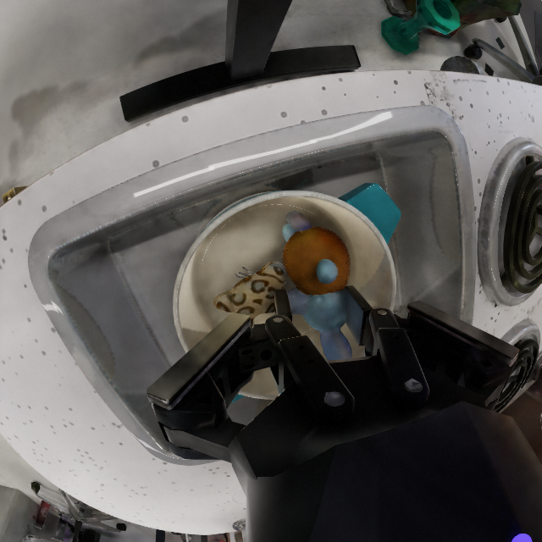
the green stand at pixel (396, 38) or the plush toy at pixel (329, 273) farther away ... The green stand.
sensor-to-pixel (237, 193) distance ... 17.9 centimeters.
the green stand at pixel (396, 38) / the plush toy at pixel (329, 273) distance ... 85.7 centimeters.
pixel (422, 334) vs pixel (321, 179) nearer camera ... Pixel (422, 334).
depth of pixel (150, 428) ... 15.0 centimeters.
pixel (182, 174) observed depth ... 10.6 centimeters.
